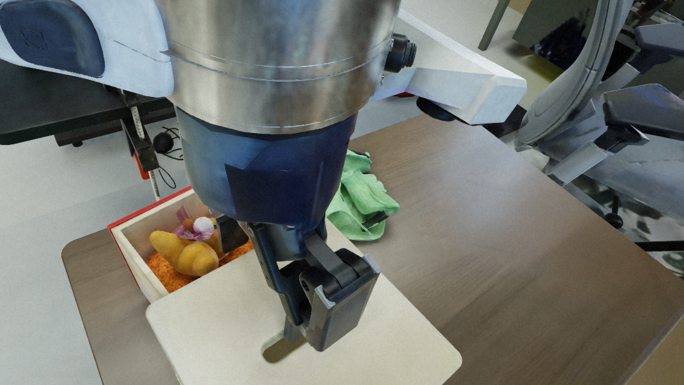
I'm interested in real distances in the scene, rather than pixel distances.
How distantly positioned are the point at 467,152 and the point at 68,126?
1.843 feet

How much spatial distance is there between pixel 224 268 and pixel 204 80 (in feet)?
0.623

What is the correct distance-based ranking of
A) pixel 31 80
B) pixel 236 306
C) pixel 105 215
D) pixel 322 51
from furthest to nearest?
pixel 105 215, pixel 31 80, pixel 236 306, pixel 322 51

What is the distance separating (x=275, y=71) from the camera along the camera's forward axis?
0.105 meters

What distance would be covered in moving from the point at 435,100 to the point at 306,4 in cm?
8.6

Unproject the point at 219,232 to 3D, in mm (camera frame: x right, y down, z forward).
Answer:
(-86, 28, 269)

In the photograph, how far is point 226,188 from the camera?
0.150 m

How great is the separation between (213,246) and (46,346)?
974 mm

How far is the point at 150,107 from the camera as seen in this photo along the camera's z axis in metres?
0.531

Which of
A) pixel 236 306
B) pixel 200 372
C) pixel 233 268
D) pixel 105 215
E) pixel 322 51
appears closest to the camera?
pixel 322 51

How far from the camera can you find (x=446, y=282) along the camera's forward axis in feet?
1.500

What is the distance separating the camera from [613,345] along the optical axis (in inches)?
17.31

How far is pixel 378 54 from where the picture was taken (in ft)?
0.408

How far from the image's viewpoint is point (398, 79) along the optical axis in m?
0.162

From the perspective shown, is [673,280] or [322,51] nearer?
[322,51]

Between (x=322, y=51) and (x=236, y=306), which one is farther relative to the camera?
(x=236, y=306)

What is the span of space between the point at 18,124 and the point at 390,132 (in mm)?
499

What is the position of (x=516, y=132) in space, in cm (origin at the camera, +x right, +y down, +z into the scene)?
(82.5, -28.2, 192.4)

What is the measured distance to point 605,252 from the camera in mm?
532

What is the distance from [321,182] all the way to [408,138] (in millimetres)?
489

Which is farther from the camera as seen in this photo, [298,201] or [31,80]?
[31,80]

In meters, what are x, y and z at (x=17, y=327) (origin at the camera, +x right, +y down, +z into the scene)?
(-0.850, 0.352, 0.970)

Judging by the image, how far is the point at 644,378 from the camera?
10.90 inches
